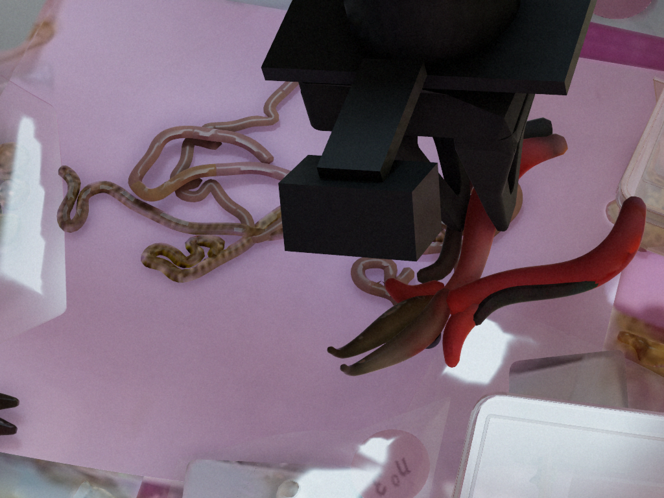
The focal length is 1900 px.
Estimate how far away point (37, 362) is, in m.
0.76
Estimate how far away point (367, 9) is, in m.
0.60
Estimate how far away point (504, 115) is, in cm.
60.9
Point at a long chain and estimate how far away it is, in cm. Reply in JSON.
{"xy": [155, 148], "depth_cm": 78.6}
